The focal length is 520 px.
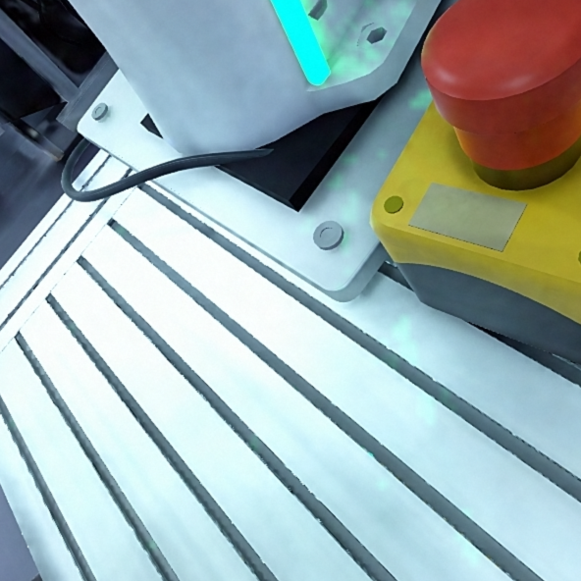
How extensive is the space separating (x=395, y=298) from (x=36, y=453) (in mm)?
200

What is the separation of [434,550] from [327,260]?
109 mm

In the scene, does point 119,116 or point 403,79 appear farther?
point 119,116

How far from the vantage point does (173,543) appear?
0.211 metres

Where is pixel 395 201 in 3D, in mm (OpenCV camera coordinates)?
(31, -26, 155)

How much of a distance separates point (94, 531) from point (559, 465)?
0.192 meters

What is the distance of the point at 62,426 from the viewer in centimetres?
27.1

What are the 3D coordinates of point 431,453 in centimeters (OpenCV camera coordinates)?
(4.8, 5.6, 17.9)

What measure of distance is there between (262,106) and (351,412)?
0.135 m

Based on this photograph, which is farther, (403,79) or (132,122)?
(132,122)

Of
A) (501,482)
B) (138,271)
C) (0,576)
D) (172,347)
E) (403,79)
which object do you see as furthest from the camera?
(0,576)

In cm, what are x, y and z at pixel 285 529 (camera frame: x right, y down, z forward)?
(-0.2, 8.8, 19.2)

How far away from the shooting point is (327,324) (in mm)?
221

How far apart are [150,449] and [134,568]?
0.047m

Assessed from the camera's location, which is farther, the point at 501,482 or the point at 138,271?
the point at 138,271

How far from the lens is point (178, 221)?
0.298 metres

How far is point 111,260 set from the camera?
31.1 centimetres

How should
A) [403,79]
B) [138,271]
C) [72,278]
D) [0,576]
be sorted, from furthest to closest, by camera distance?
[0,576]
[72,278]
[138,271]
[403,79]

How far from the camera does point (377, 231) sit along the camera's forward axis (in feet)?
0.519

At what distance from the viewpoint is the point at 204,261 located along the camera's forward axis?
0.273 meters

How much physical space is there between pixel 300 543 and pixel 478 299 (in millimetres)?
106

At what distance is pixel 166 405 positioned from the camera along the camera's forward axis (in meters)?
0.244

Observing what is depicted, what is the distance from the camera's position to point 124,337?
277mm
